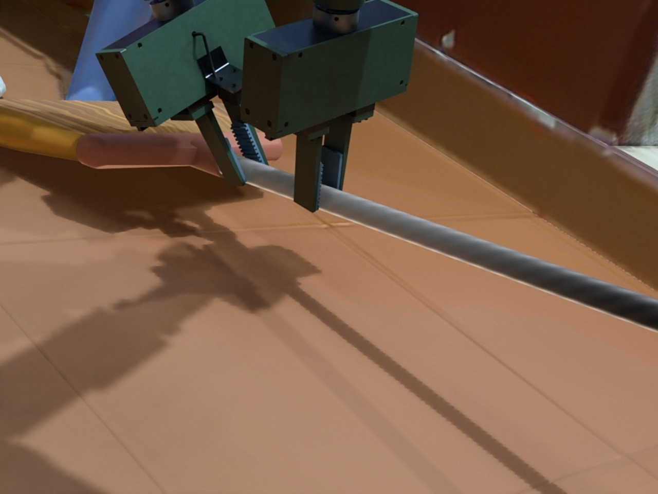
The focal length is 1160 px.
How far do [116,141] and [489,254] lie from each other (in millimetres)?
370

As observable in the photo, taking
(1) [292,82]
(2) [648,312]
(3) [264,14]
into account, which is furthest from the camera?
(3) [264,14]

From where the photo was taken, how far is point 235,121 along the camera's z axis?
41.54 inches

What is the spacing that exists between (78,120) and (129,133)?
5.4 centimetres

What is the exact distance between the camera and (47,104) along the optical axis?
1128 mm

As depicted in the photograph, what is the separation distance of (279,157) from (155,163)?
165 mm

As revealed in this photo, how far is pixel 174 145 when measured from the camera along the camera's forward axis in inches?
42.70

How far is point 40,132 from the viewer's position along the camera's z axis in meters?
1.052

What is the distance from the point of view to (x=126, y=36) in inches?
38.95

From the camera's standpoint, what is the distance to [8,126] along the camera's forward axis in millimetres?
1062

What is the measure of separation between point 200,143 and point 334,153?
169 millimetres

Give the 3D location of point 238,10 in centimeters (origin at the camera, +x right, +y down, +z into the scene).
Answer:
(-7.9, -20.7, 101.8)

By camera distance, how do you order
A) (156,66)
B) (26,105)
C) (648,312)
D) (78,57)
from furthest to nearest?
1. (78,57)
2. (26,105)
3. (156,66)
4. (648,312)

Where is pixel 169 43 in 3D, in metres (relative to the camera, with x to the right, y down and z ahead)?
(-0.134, -0.171, 0.976)

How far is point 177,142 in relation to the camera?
1092 millimetres

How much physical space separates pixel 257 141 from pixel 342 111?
0.138 metres

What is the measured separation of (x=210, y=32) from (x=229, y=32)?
19 mm

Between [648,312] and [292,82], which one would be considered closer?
[648,312]

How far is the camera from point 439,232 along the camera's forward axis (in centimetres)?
90.6

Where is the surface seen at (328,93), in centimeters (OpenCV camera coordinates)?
(0.0, -12.1, 91.8)

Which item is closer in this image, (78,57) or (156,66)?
(156,66)

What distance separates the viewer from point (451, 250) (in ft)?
2.939

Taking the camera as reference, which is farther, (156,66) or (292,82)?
(156,66)
